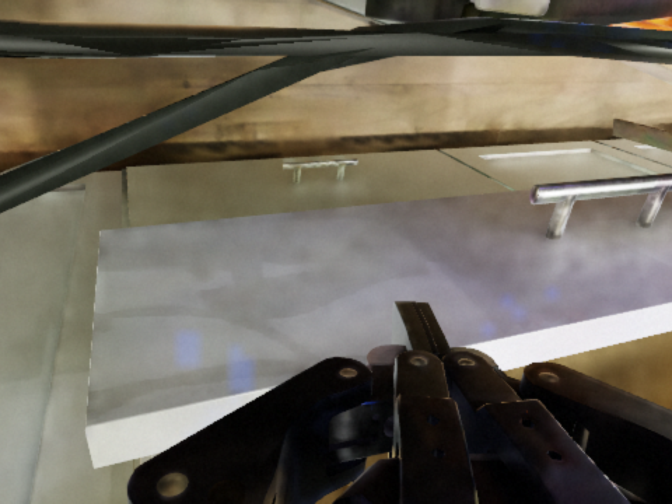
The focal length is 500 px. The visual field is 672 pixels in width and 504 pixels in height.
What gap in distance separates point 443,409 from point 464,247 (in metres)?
0.204

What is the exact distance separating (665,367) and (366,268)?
0.440 m

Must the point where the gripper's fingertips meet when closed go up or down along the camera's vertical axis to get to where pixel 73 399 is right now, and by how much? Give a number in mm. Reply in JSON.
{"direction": "down", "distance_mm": 83}

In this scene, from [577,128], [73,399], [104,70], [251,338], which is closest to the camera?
[251,338]

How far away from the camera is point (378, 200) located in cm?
76.1

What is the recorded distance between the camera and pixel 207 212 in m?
0.687

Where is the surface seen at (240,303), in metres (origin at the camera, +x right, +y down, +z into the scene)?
(-0.044, 0.023, 0.227)

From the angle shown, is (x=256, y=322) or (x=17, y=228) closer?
(x=256, y=322)

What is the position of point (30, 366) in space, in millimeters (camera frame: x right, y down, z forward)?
(-254, 95, 412)

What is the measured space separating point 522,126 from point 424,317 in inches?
49.53

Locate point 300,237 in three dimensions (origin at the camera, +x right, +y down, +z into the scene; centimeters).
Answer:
(-2.1, -0.8, 29.0)

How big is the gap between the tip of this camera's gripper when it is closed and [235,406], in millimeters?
67

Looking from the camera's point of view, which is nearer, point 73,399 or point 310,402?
point 310,402

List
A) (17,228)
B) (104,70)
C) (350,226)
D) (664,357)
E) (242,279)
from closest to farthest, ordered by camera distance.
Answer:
1. (242,279)
2. (350,226)
3. (664,357)
4. (17,228)
5. (104,70)

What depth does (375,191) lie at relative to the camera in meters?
0.797

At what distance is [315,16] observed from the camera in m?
0.978

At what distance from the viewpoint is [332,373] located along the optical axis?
0.383 ft

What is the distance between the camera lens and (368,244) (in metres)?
0.287

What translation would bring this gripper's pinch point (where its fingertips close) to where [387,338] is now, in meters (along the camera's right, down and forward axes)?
(-0.003, 0.010, 0.040)

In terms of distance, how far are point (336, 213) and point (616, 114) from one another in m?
1.347

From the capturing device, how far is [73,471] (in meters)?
0.314

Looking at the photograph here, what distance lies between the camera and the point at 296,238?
0.945ft

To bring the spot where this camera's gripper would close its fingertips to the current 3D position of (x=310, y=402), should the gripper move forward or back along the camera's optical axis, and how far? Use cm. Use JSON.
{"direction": "back", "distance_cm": 6.6}

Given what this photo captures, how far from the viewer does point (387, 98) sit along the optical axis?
1112mm

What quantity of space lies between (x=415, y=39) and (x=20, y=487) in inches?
14.40

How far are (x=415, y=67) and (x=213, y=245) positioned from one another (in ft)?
3.120

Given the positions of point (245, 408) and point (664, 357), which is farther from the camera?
point (664, 357)
